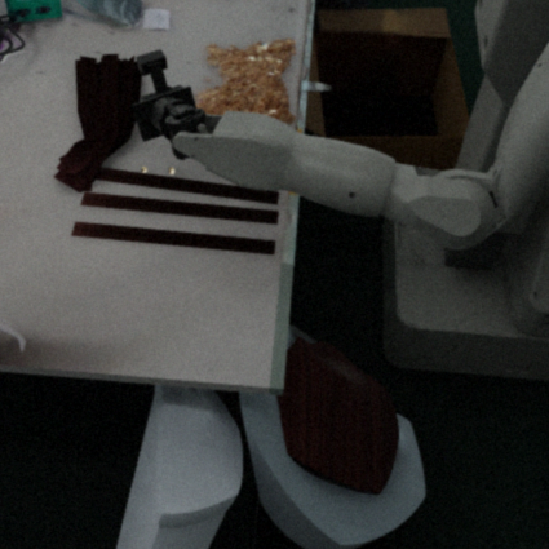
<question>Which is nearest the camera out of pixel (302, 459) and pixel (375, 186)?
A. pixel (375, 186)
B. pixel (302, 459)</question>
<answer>A</answer>
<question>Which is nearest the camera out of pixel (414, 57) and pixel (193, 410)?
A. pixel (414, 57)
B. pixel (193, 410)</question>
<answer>B</answer>
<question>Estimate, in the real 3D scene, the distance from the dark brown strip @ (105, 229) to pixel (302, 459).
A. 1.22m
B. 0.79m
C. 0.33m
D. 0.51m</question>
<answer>D</answer>
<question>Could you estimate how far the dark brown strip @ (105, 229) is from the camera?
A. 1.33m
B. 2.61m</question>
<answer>A</answer>
